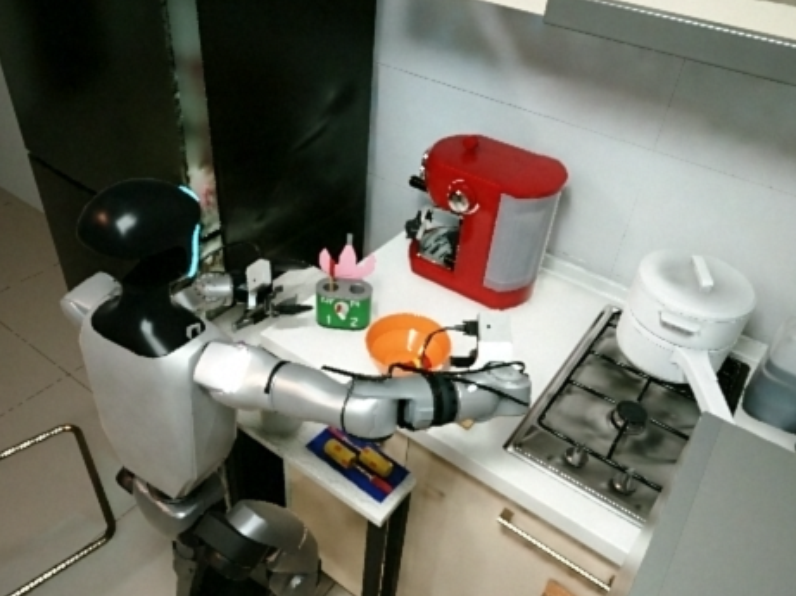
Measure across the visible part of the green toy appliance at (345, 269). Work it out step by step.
Real span ≈ 18.6 cm
Edge pixels: (341, 329), (349, 233)
Span in pixels = √((349 − 341)² + (329 − 233)²) = 96 px
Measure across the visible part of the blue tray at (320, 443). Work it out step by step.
Real span ≈ 17.0 cm
Edge pixels: (320, 431), (395, 488)
Span in pixels = √((395 − 320)² + (488 − 431)²) = 94 px
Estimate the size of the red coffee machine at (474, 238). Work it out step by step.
Real span ≈ 32.5 cm
Edge pixels: (458, 293), (503, 141)
Span in pixels = √((503 − 458)² + (293 − 141)²) = 159 px
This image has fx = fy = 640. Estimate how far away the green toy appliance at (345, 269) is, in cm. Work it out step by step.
Distance from the camera = focal length × real span / span in pixels = 640 × 18.6 / 96 = 124.0 cm
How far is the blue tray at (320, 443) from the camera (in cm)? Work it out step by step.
Distance from the camera = focal length × real span / span in pixels = 640 × 17.0 / 94 = 115.7 cm
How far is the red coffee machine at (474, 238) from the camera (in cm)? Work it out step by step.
Distance from the camera = focal length × real span / span in pixels = 640 × 32.5 / 159 = 130.8 cm
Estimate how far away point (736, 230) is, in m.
1.187
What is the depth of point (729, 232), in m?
1.196
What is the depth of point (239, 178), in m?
1.191
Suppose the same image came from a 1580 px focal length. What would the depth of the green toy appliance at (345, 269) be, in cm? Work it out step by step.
Distance from the camera = focal length × real span / span in pixels = 1580 × 18.6 / 96 = 306.1 cm
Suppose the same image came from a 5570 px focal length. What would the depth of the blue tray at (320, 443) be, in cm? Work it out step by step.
Distance from the camera = focal length × real span / span in pixels = 5570 × 17.0 / 94 = 1007.3 cm
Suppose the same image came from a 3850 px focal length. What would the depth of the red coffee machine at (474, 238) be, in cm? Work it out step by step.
Distance from the camera = focal length × real span / span in pixels = 3850 × 32.5 / 159 = 786.9 cm
